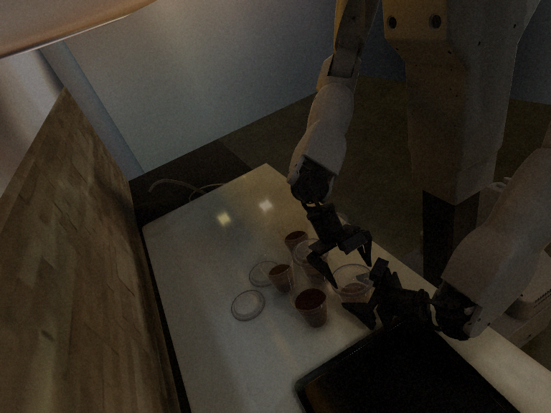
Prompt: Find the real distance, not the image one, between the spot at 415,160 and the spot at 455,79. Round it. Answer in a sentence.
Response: A string stretched from the spot at 415,160 to the spot at 455,79 would measure 0.29 meters.

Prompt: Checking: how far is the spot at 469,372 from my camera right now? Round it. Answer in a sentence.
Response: Along the camera's viewing axis, the spot at 469,372 is 0.59 meters out.

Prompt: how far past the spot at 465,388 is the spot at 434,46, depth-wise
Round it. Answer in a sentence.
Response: In this image, the spot at 434,46 is behind the spot at 465,388 by roughly 0.11 meters.

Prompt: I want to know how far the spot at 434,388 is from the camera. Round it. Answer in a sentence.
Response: From the viewpoint of this photo, the spot at 434,388 is 0.58 meters away.

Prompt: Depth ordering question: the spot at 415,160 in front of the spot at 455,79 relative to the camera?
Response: no

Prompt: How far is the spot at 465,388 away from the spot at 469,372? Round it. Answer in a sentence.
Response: The distance of the spot at 465,388 from the spot at 469,372 is about 0.03 meters.

